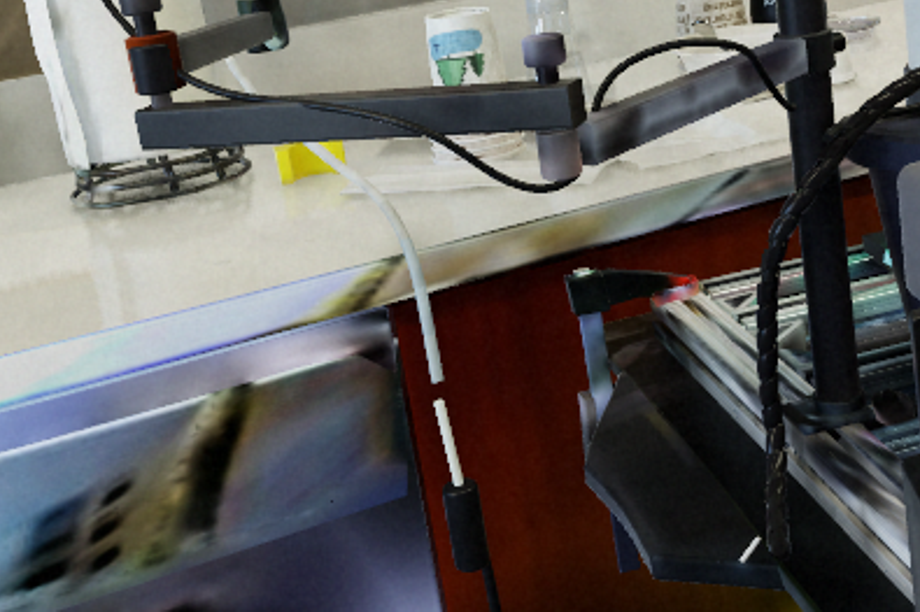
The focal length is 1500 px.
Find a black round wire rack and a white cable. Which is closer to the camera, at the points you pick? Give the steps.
Black round wire rack: pixel (103, 173), depth ≈ 137.5 cm
White cable: pixel (322, 154), depth ≈ 121.9 cm
Compare the depths: 121.9 < 137.5
Closer to the camera: white cable
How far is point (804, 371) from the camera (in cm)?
96.9
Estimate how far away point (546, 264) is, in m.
1.21
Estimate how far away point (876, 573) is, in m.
0.79
